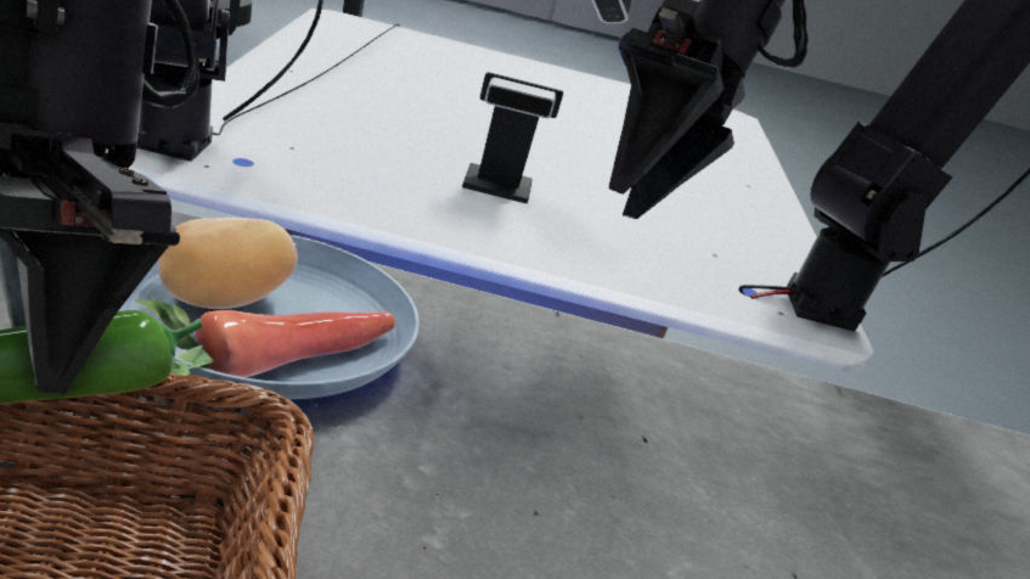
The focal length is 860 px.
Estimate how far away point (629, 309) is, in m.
0.71
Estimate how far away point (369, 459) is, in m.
0.48
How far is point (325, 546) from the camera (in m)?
0.42
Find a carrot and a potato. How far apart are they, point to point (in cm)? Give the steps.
Carrot: at (219, 347), depth ≈ 48.5 cm
Potato: at (208, 247), depth ≈ 53.4 cm
Difference in the image plane ≈ 6.8 cm
Depth difference = 53.4 − 48.5 = 4.9 cm
Straight-line distance = √(difference in the image plane² + depth difference²) = √(6.8² + 4.9²) = 8.4 cm
